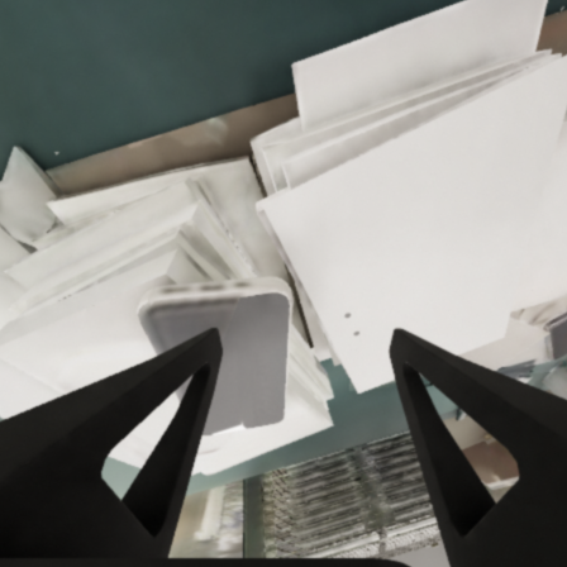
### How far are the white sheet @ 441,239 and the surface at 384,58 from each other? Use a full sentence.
The distance of the white sheet @ 441,239 from the surface at 384,58 is about 12.5 cm.

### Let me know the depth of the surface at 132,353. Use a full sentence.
The range from the camera to the surface at 132,353 is 15.3 cm.

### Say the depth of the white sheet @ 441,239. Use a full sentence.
The white sheet @ 441,239 has a depth from the camera of 16.1 cm.

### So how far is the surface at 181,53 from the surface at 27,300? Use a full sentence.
Measured in 3D, the distance from the surface at 181,53 to the surface at 27,300 is 21.4 cm.

